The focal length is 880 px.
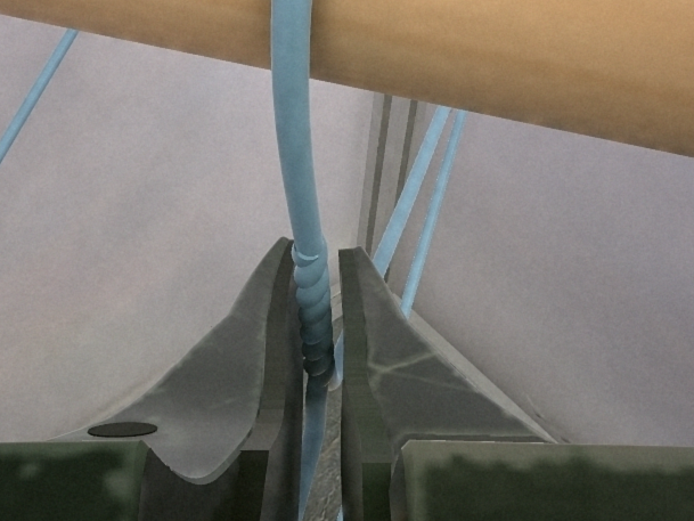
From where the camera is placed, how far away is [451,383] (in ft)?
0.292

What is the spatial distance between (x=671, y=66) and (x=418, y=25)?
0.023 m

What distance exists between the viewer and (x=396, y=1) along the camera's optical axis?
0.082 meters

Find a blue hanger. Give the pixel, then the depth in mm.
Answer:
[294, 174], 95 mm

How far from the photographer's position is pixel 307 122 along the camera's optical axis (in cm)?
8.9

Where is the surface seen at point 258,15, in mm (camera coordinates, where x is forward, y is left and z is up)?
(86, 9, 24)

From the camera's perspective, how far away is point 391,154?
0.685 m

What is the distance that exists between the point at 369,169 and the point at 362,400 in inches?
25.31

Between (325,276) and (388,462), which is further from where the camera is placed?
(325,276)

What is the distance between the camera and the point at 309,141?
9.2cm

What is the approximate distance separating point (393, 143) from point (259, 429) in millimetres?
612

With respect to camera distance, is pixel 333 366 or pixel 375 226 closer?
pixel 333 366

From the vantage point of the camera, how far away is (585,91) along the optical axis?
83mm

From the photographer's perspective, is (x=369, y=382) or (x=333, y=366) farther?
(x=333, y=366)

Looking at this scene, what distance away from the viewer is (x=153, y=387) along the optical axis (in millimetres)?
88

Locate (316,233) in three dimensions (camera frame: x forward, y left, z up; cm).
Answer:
(10.8, 0.4, 0.3)

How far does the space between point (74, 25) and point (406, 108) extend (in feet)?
1.865

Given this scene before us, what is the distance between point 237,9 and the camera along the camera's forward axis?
86mm
